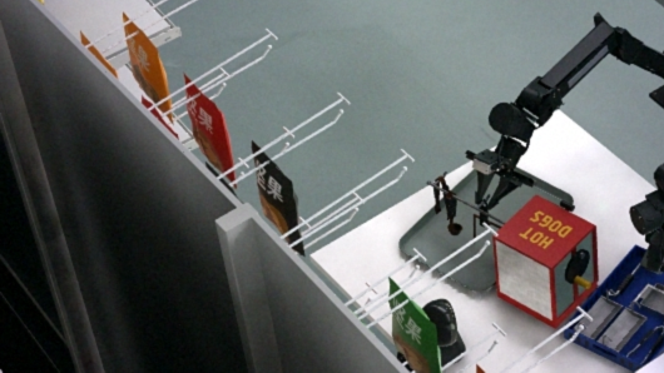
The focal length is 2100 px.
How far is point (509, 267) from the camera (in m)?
4.41
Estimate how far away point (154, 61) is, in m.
3.92
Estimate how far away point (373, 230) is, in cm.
469.4
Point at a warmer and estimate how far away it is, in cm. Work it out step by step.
Pixel: (548, 264)
Edges: (494, 265), (589, 222)
Span in the image = √((589 - 494)² + (265 - 222)²) = 104 px
Real span ≈ 22.3 cm
Distance from the camera = focal length · real span / span in the image = 2100 · 22.3 / 104 = 450.3 cm
